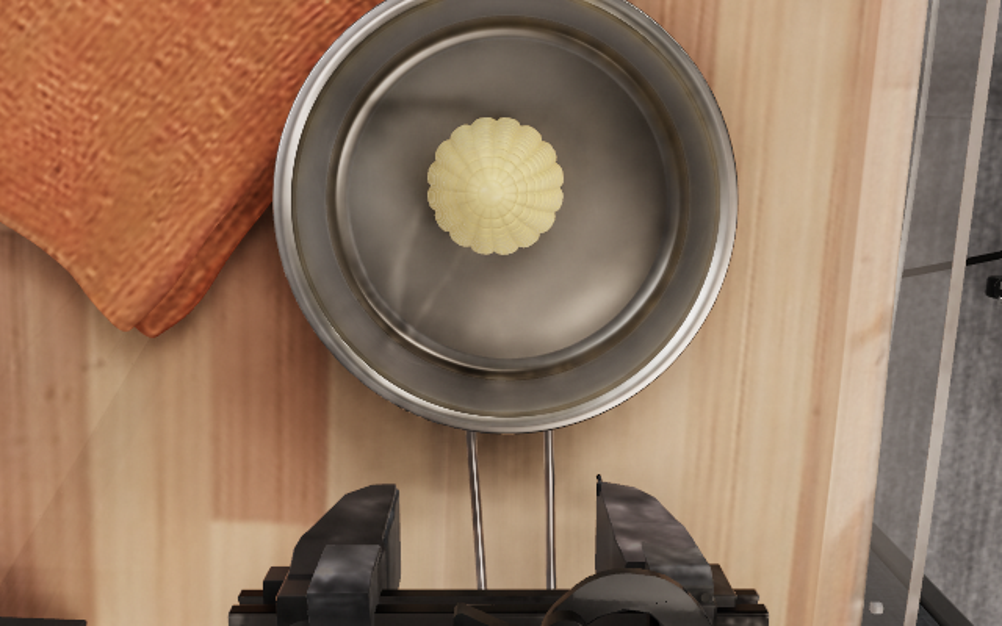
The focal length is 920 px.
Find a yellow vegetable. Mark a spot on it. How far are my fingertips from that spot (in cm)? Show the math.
Where the fingertips would meet: at (499, 525), depth: about 20.9 cm
Yellow vegetable: at (493, 197), depth: about 17.6 cm
Forward = object depth - fingertip depth = 17.6 - 20.9 = -3.3 cm
Right of the fingertips: about -0.1 cm
Down from the fingertips: about -7.1 cm
Straight-line distance = sqrt(forward^2 + right^2 + down^2) = sqrt((-3.3)^2 + (-0.1)^2 + (-7.1)^2) = 7.8 cm
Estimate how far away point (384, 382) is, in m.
0.20
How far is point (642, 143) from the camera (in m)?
0.21
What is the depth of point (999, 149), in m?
0.80
